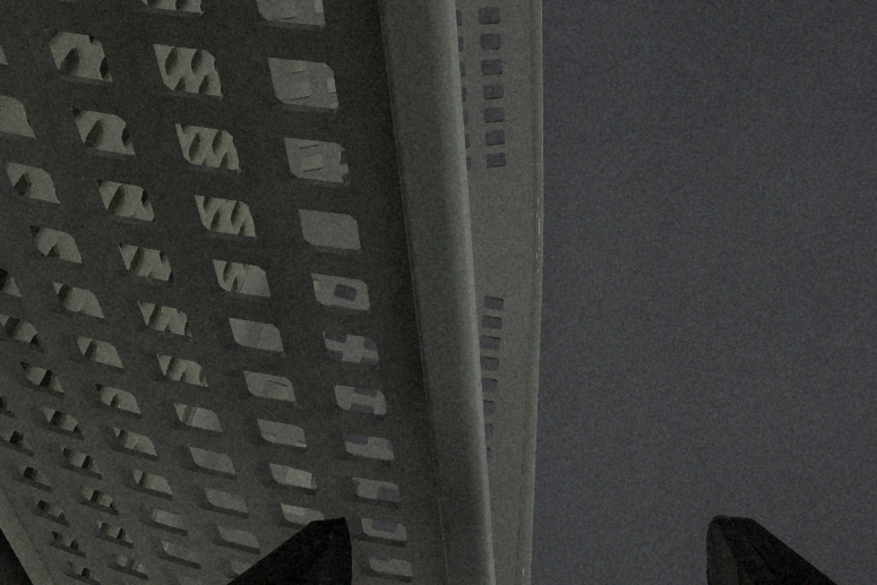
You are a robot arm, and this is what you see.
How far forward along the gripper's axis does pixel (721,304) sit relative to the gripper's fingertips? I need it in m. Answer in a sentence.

I'd say 0.294 meters.

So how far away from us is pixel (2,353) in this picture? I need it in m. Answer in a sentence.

The camera is 0.164 meters from pixel (2,353).

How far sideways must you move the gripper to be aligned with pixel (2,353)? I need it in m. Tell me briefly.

0.082 meters left, more or less.

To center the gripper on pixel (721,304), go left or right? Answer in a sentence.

I'd say right.

